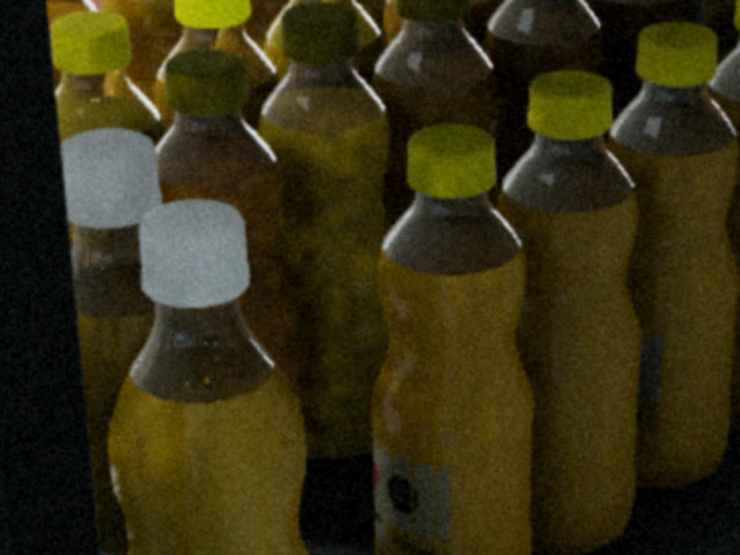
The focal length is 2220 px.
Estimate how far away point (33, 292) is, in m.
0.58
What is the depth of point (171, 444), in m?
0.67
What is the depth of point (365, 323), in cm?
94.6
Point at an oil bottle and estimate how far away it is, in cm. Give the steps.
Pixel: (195, 408)
Endpoints: (127, 527), (297, 518)
Size in the image = sqrt((297 - 127)^2 + (527 - 518)^2) = 170 px
Physical size ≈ 5.4 cm
Depth = focal length * physical size / size in the image = 2220 * 5.4 / 170 = 70.5 cm
